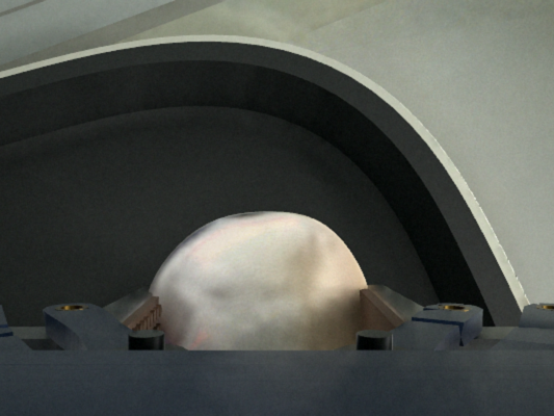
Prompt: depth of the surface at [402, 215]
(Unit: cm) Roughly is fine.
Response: Looks like 26 centimetres.

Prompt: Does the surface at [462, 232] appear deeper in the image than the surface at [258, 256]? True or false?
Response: True.

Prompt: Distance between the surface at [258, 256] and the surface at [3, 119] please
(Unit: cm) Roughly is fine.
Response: approx 16 centimetres

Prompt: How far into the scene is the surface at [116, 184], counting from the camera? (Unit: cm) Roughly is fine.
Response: Its depth is about 27 centimetres.

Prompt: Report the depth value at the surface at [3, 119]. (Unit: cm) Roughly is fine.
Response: 26 centimetres from the camera.

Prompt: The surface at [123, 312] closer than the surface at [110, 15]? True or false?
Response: True.

